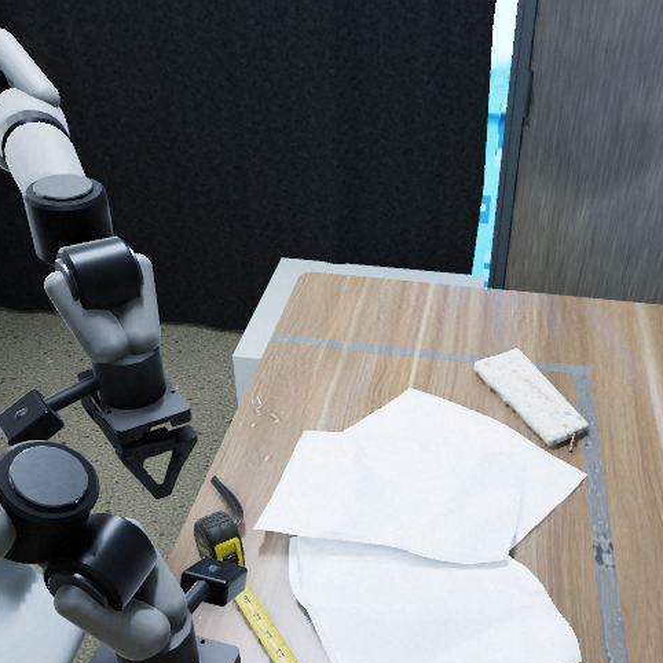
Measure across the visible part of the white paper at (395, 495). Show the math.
Physical size ≈ 27.7 cm
Edge pixels: (280, 479), (518, 513)
Size in the image = √((518 − 280)² + (513 − 479)²) = 240 px
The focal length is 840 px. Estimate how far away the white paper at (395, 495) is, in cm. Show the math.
Depth = focal length × physical size ÷ size in the image = 840 × 27.7 ÷ 240 = 97.0 cm
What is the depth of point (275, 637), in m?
0.815
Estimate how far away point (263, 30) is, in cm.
223.6
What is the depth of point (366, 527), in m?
0.912
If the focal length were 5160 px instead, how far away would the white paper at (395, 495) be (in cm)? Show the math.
Depth = focal length × physical size ÷ size in the image = 5160 × 27.7 ÷ 240 = 595.5 cm
